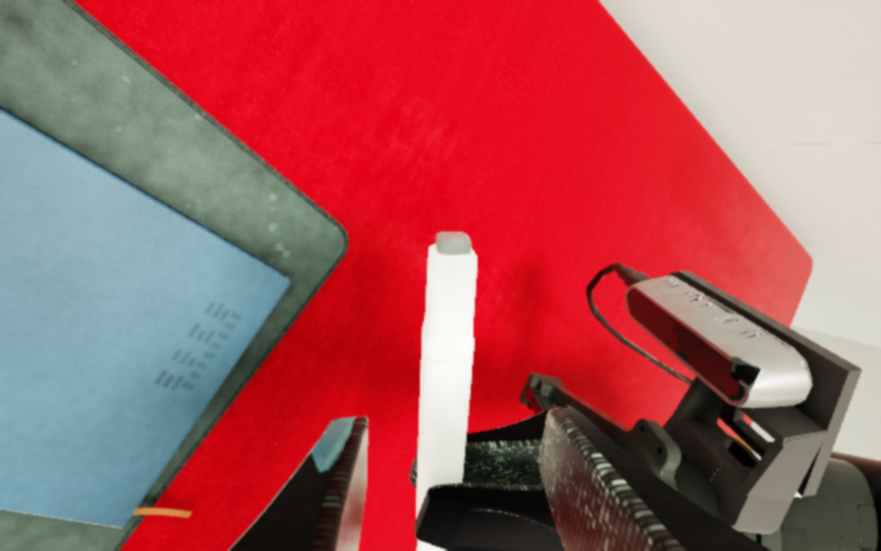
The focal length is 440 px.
How far should the hand move laterally to line up with pixel (549, 307) in millimetres? Count left as positive.
-125
The white pen at (448, 408) closer than 90 millimetres to the fingertips? Reply YES or NO.
YES.
How far should the end effector advance along its axis to be level with pixel (285, 382) in millimetres?
161
